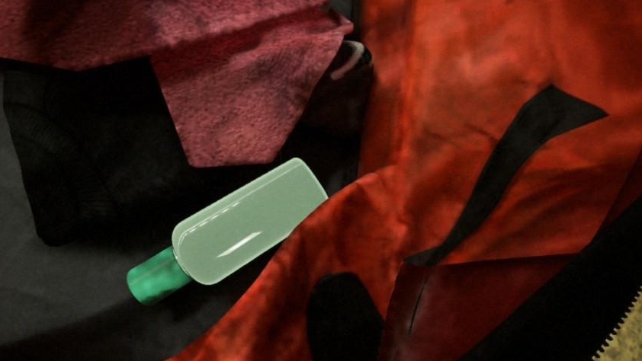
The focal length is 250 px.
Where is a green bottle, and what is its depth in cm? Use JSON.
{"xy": [199, 254], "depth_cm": 12.7}
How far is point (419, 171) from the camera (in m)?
0.118
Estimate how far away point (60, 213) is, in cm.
12.6
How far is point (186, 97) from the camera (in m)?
0.128
